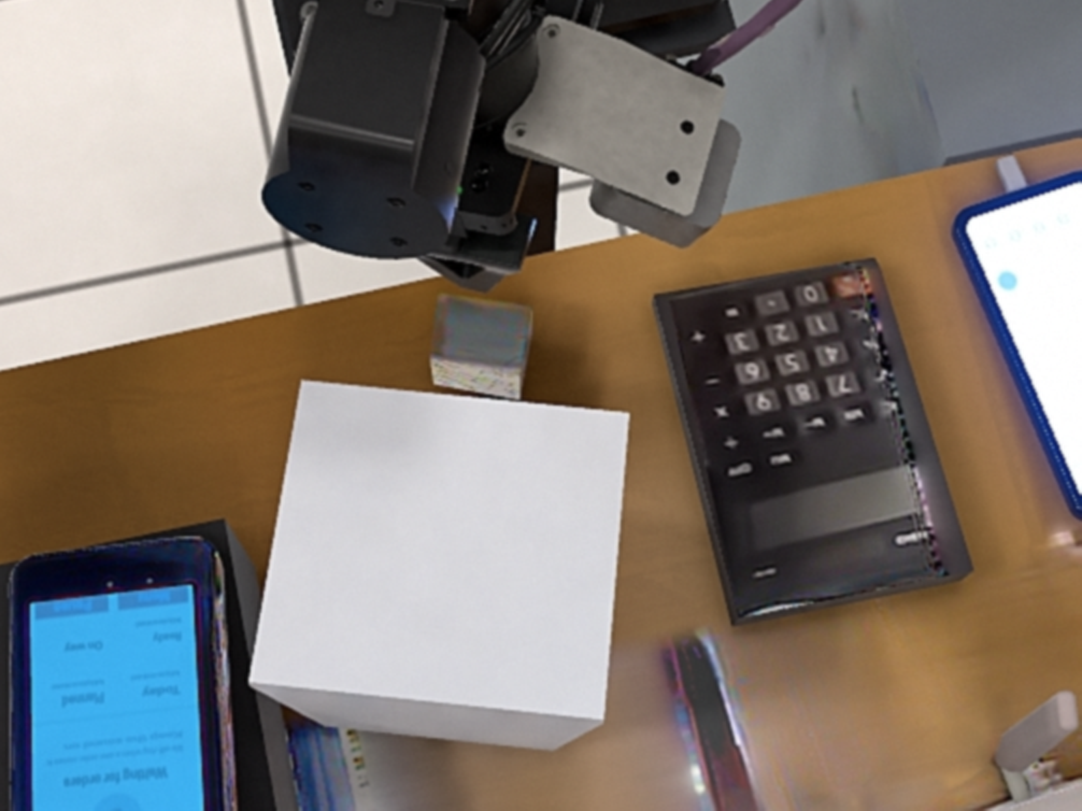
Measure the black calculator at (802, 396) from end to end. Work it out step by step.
Physical size ≈ 15.2 cm
Edges: (772, 274), (853, 603)
Apparent size = √((853 - 772)² + (603 - 274)²) = 339 px
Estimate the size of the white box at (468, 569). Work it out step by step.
Physical size ≈ 12.8 cm
Edges: (271, 549), (614, 584)
Apparent size = √((614 - 271)² + (584 - 549)²) = 345 px
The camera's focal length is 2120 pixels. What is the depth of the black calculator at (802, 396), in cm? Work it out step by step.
Depth = focal length · physical size / apparent size = 2120 · 15.2 / 339 = 95.1 cm
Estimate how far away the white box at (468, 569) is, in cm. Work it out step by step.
Depth = focal length · physical size / apparent size = 2120 · 12.8 / 345 = 78.7 cm
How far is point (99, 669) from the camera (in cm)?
80.1
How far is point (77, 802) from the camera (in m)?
0.778
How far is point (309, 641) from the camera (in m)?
0.770
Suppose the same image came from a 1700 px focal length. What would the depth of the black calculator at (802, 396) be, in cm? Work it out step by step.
Depth = focal length · physical size / apparent size = 1700 · 15.2 / 339 = 76.2 cm
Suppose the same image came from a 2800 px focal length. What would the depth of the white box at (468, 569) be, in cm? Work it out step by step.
Depth = focal length · physical size / apparent size = 2800 · 12.8 / 345 = 103.9 cm
